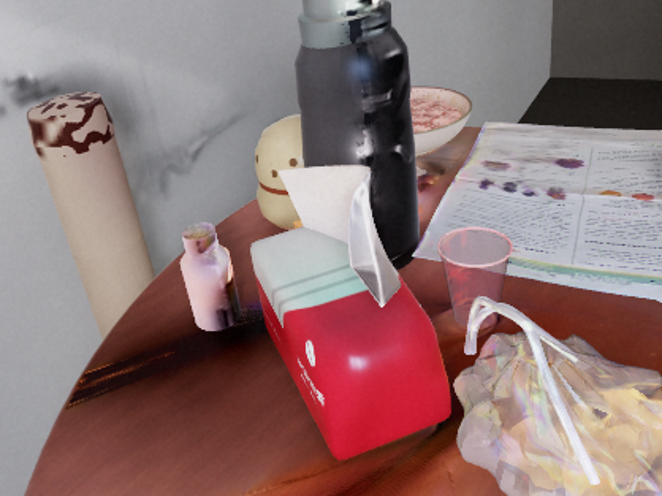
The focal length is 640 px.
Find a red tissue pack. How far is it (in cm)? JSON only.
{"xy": [369, 374], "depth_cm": 44.0}
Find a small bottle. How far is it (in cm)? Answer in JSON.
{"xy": [209, 308], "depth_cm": 61.4}
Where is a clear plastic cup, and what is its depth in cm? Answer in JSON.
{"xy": [469, 262], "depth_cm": 58.6}
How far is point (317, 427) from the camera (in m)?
0.502
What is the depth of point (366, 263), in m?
0.463
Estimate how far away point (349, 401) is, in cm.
44.5
